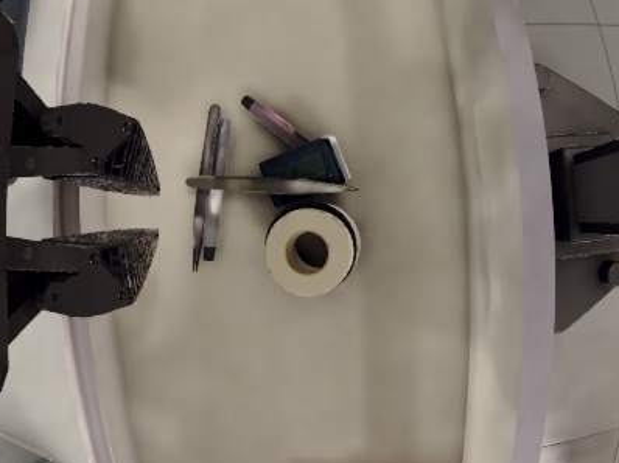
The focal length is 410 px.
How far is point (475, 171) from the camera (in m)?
0.23
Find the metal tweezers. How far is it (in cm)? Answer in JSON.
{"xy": [201, 199], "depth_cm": 28.3}
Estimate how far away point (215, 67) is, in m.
0.29
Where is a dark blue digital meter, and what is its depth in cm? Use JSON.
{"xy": [325, 154], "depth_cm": 24.2}
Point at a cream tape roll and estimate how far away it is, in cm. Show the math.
Location: (318, 283)
Edge pixels: (277, 220), (339, 282)
Apparent span = √((339 − 277)² + (282 − 220)²) = 88 px
Actual span ≈ 4.7 cm
Distance = focal length × actual span ÷ apparent span = 410 × 4.7 ÷ 88 = 21.9 cm
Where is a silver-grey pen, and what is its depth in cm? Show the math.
Location: (213, 196)
Edge pixels: (209, 247), (215, 189)
Apparent span = √((215 − 209)² + (247 − 189)²) = 58 px
Actual span ≈ 3.9 cm
Distance = focal length × actual span ÷ apparent span = 410 × 3.9 ÷ 58 = 27.6 cm
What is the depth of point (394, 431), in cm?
25.4
